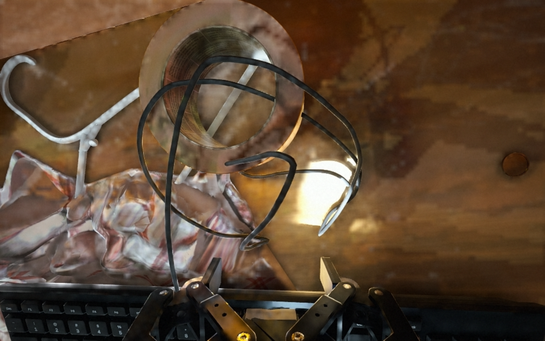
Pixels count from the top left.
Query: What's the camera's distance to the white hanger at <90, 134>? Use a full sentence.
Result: The distance between the lens and the white hanger at <90, 134> is 8.6 inches.
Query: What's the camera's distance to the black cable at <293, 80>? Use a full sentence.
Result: The distance between the lens and the black cable at <293, 80> is 5.0 inches.
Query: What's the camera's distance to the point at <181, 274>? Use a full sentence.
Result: The distance between the lens and the point at <181, 274> is 7.7 inches.
